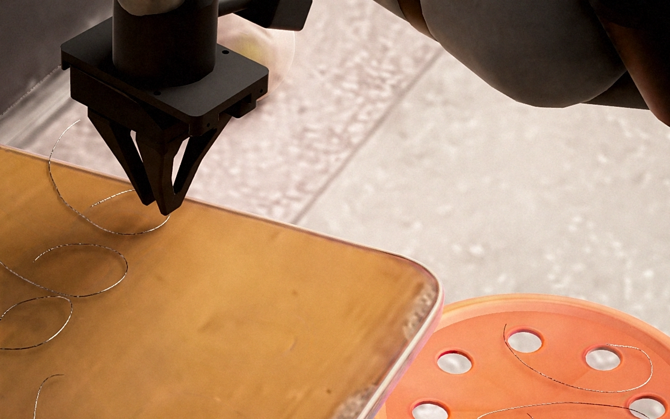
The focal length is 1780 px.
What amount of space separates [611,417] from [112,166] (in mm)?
1011

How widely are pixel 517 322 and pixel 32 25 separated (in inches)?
41.97

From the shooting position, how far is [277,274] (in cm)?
101.0

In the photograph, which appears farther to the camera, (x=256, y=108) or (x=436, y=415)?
(x=256, y=108)

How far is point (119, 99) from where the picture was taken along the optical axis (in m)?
0.974

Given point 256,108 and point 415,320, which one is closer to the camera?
point 415,320

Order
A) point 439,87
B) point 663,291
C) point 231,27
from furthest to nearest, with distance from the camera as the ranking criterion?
point 439,87 > point 231,27 > point 663,291

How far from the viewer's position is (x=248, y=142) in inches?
87.21

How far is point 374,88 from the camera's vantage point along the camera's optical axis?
232.9cm

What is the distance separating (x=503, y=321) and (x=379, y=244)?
66.3cm

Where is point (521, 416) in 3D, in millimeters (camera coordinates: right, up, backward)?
(136, -150, -1296)

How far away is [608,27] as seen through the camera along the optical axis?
0.637 meters

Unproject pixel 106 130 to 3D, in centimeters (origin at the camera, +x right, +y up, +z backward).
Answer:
(-12.7, 4.4, -99.2)

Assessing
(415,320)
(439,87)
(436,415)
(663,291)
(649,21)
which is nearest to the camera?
(649,21)

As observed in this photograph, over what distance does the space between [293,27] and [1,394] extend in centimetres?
27.7

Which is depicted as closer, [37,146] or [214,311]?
[214,311]

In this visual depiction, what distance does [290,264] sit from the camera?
1018 mm

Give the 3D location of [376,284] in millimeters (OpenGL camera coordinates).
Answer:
(23, -42, -1002)

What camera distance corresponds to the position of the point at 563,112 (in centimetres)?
228.6

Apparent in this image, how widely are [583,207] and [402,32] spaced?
1.545 feet

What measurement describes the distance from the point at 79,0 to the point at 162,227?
53.09 inches

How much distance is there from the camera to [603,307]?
1.388 meters

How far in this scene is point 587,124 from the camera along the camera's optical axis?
7.417 ft
